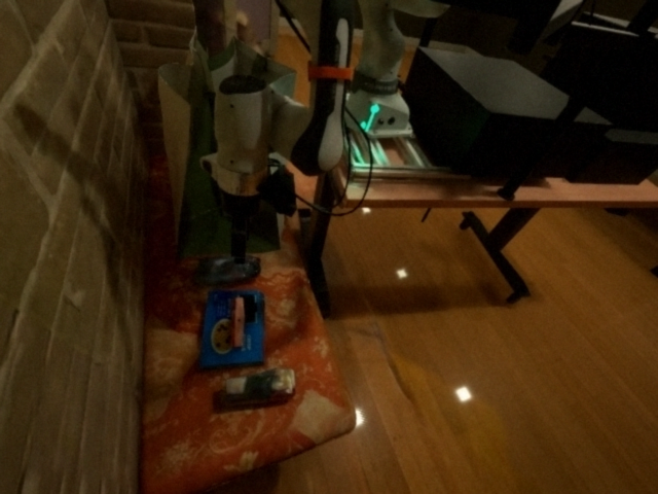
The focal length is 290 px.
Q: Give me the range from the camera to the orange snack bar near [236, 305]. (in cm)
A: approximately 74.2 cm
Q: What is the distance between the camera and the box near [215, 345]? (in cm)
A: approximately 67.6 cm
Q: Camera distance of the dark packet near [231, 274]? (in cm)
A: approximately 79.2 cm
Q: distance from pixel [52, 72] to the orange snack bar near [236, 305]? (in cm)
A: approximately 54.1 cm
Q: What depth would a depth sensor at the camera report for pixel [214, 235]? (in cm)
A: approximately 86.2 cm
